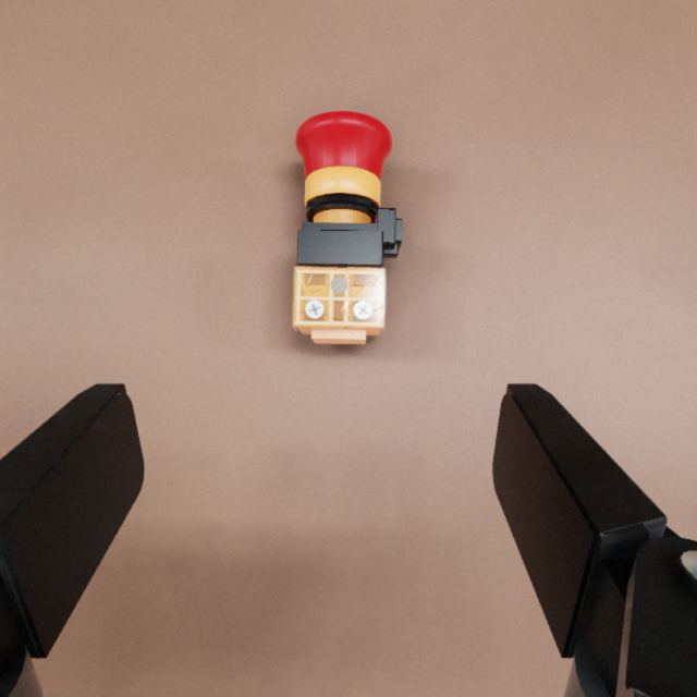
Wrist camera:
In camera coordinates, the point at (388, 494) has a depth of 201 millimetres.
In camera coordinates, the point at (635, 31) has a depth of 226 millimetres.
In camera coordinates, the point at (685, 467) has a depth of 201 millimetres.
